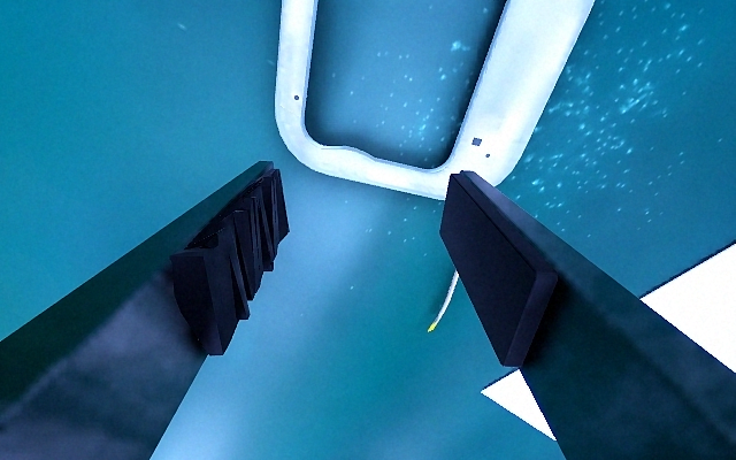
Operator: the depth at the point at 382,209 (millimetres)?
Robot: About 133 millimetres from the camera.
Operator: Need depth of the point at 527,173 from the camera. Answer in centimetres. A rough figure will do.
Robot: Roughly 12 centimetres from the viewpoint.
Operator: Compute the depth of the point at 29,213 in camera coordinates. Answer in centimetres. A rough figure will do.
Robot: Maybe 14 centimetres.
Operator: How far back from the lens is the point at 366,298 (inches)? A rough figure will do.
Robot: Maybe 6 inches.
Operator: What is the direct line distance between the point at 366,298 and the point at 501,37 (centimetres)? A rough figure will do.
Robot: My estimate is 12 centimetres.
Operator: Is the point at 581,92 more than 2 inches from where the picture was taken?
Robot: Yes
